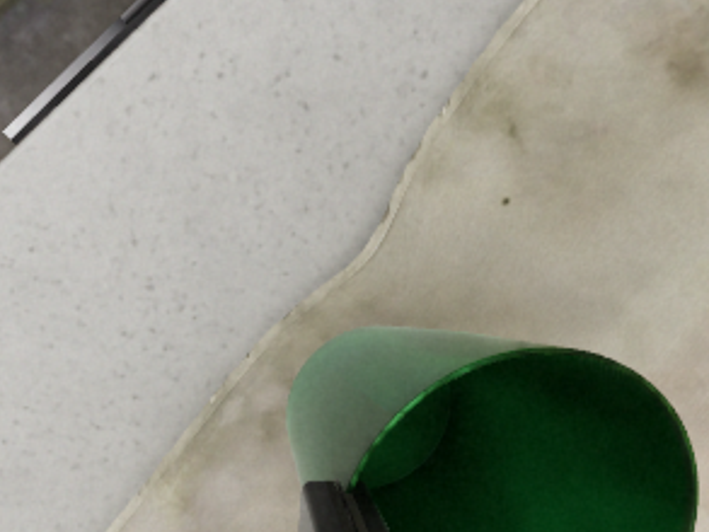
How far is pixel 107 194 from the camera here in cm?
25.2

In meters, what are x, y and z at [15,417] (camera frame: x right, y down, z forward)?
(-0.111, 0.049, 0.251)

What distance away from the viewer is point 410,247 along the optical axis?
0.289m

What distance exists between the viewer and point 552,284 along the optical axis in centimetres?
31.4

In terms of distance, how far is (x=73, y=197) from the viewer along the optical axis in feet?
0.814

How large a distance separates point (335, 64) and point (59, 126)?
88 millimetres

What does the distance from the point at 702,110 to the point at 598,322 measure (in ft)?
0.254

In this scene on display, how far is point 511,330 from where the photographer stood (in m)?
0.311

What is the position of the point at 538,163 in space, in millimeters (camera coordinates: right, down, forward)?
(57, -32, 303)

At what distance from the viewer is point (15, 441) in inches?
9.95

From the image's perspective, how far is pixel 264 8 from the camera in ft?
0.859

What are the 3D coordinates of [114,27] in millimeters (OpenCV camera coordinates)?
(-89, -87, 304)

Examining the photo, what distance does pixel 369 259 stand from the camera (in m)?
0.280

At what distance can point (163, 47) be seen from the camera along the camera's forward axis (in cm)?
25.2
